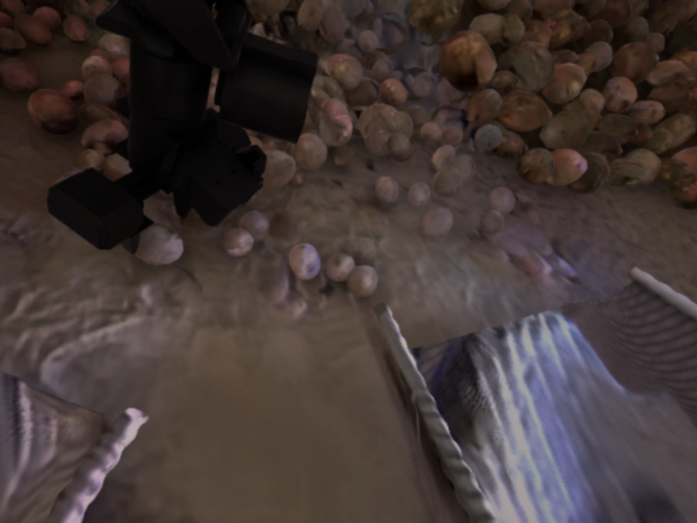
Query: Is the reddish brown potato at 32,26 more in the foreground than pixel 576,162?
A. Yes
B. No
Result: A
Query: In terms of distance to the camera, which is greater: pixel 88,445 or pixel 246,198?
A. pixel 88,445
B. pixel 246,198
Result: B
Query: How far does the reddish brown potato at 32,26 sit from pixel 246,198?
A. 48 cm
B. 24 cm
Result: A
Query: Less than 150 cm from the camera: is that where pixel 551,164 is?
A. Yes
B. No
Result: A
Query: please estimate depth for pixel 396,34
A. 76 cm
B. 148 cm
Result: A
Query: What's the camera's distance to pixel 667,405?
A. 38 cm
B. 58 cm
Result: B
